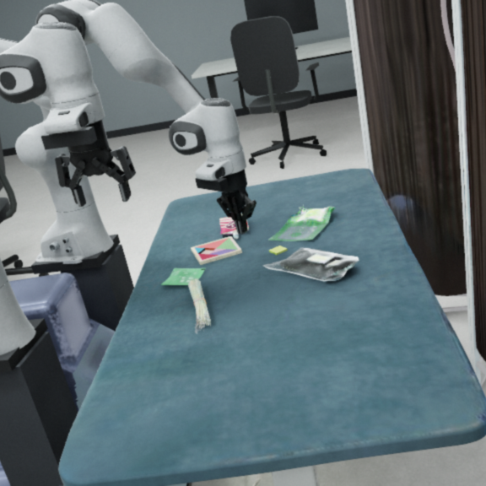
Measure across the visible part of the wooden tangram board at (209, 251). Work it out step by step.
Physical size ≈ 11.8 cm
Opposite edges: (195, 256), (237, 244)
Size in the image = √((237 − 195)² + (256 − 244)²) = 44 px
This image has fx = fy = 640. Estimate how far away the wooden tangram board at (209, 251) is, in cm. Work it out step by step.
Distance from the camera = focal length × physical size ÷ size in the image = 640 × 11.8 ÷ 44 = 171.6 cm
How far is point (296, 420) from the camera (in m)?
1.05
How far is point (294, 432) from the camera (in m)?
1.02
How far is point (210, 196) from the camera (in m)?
2.23
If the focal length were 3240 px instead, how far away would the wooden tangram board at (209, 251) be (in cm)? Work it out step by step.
Distance from the camera = focal length × physical size ÷ size in the image = 3240 × 11.8 ÷ 44 = 868.9 cm
